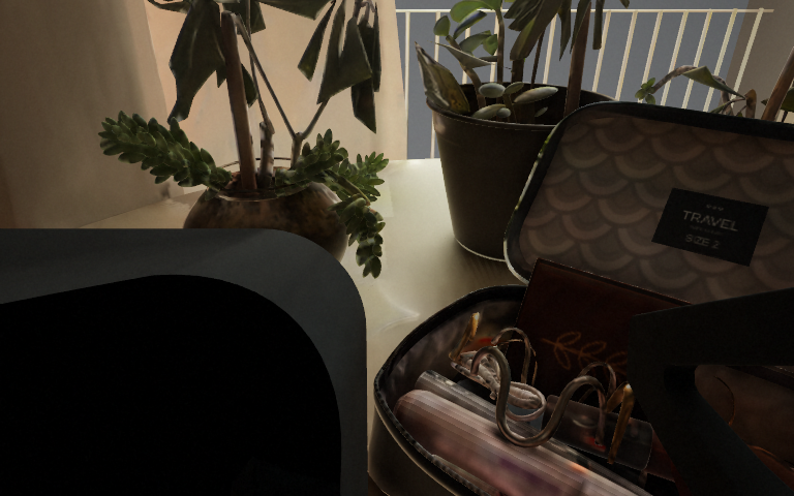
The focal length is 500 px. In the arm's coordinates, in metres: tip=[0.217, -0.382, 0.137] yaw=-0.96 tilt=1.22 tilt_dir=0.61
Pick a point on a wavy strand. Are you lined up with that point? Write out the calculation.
Wavy strand: pixel (613, 401)
Going straight down, the gripper lands: below the image
Error right in the image: about 0.086 m
Error up in the image: about 0.062 m
Image right, in the arm's axes = (cos(yaw), sin(yaw)) = (cos(-0.96), sin(-0.96)) = (0.574, -0.819)
Image up, in the arm's axes = (-sin(yaw), cos(yaw)) = (0.819, 0.574)
Move = error right * image right + error up * image up = 0.086 * (0.574, -0.819) + 0.062 * (0.819, 0.574) = (0.100, -0.035) m
Target = tip + move = (0.217, -0.382) + (0.100, -0.035) = (0.317, -0.417) m
Length of the move = sqrt(0.100^2 + (-0.035)^2) = 0.106 m
Lined up (within 0.02 m)? 0.106 >= 0.02, so no
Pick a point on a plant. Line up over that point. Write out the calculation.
Plant: pixel (468, 133)
Going straight down, the gripper lands: below the image
Error right in the image: about 0.048 m
Error up in the image: about 0.246 m
Image right, in the arm's axes = (cos(yaw), sin(yaw)) = (cos(-0.96), sin(-0.96)) = (0.574, -0.819)
Image up, in the arm's axes = (-sin(yaw), cos(yaw)) = (0.819, 0.574)
Move = error right * image right + error up * image up = 0.048 * (0.574, -0.819) + 0.246 * (0.819, 0.574) = (0.229, 0.102) m
Target = tip + move = (0.217, -0.382) + (0.229, 0.102) = (0.446, -0.280) m
Length of the move = sqrt(0.229^2 + 0.102^2) = 0.251 m
Lined up to begin with (within 0.02 m)? 0.251 >= 0.02, so no
